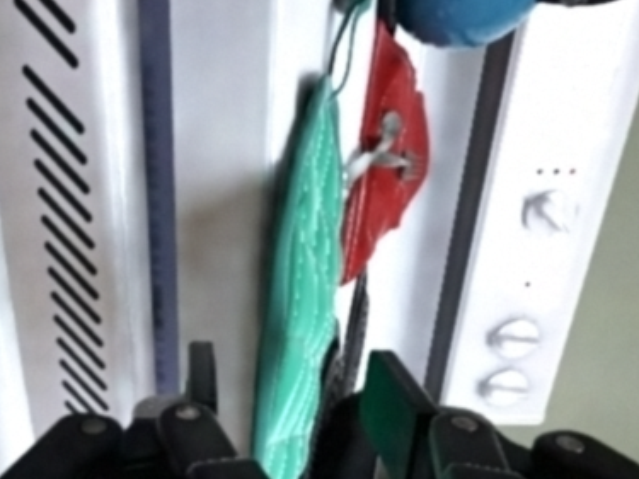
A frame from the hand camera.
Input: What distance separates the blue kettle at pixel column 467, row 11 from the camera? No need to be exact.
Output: 47 cm
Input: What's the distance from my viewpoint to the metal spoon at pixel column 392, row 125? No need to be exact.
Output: 52 cm
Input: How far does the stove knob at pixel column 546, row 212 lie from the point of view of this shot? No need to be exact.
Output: 72 cm
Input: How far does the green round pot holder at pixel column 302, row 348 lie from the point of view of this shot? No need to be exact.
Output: 21 cm
